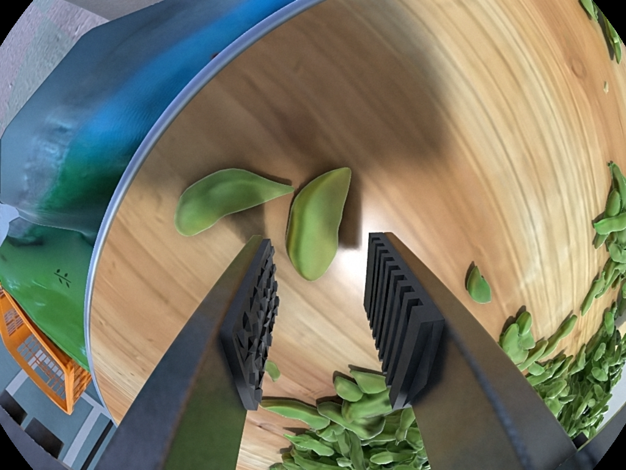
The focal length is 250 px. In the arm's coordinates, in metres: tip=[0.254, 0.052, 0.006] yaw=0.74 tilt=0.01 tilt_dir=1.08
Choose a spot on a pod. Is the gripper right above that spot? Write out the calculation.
Pod: pixel (326, 193)
Where the gripper would land: (321, 254)
Gap right in the picture ≈ 0.002 m
Gap up in the picture ≈ 0.020 m
Picture right, in the arm's axes = (cos(yaw), sin(yaw)) = (cos(0.74), sin(0.74)) = (0.738, 0.674)
Picture up, in the arm's axes = (-sin(yaw), cos(yaw)) = (-0.674, 0.738)
Move = gap right × picture right + gap up × picture up = 0.002 × (0.738, 0.674) + 0.020 × (-0.674, 0.738) = (-0.012, 0.016) m
Target = tip + move = (0.254, 0.052) + (-0.012, 0.016) = (0.242, 0.068) m
Distance to move = √((-0.012)² + 0.016²) = 0.02000 m
Lined up (within 0.02 m)? 0.02000 ≥ 0.02, so no
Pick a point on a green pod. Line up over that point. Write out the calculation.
Green pod: pixel (359, 424)
Where the gripper would land: (321, 254)
Gap right in the picture ≈ 0.020 m
Gap up in the picture ≈ -0.104 m
Picture right, in the arm's axes = (cos(yaw), sin(yaw)) = (cos(0.74), sin(0.74)) = (0.738, 0.674)
Picture up, in the arm's axes = (-sin(yaw), cos(yaw)) = (-0.674, 0.738)
Move = gap right × picture right + gap up × picture up = 0.020 × (0.738, 0.674) + (-0.104) × (-0.674, 0.738) = (0.085, -0.063) m
Target = tip + move = (0.254, 0.052) + (0.085, -0.063) = (0.339, -0.011) m
Distance to move = √(0.085² + (-0.063)²) = 0.106 m
Already lined up (within 0.02 m)? 0.106 ≥ 0.02, so no
